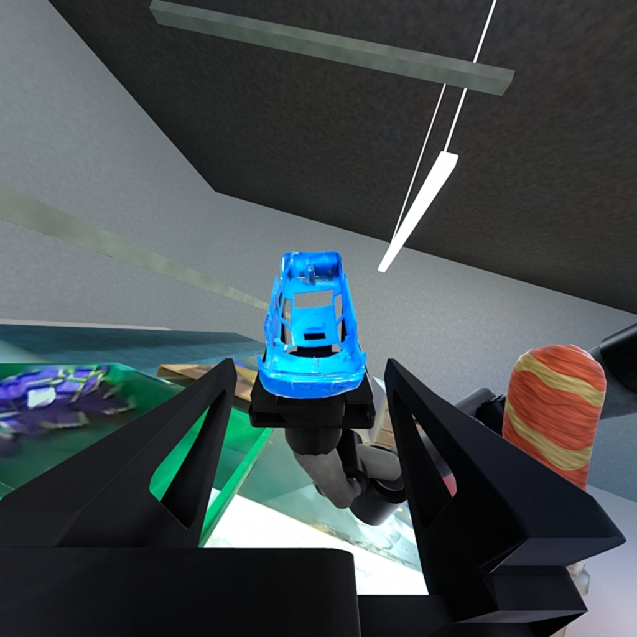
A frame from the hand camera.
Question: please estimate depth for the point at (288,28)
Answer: 0.55 metres

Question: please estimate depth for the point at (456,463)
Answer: 0.06 metres

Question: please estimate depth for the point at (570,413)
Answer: 0.13 metres

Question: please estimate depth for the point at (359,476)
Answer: 0.24 metres

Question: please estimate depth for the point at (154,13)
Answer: 0.60 metres

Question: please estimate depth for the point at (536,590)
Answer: 0.05 metres

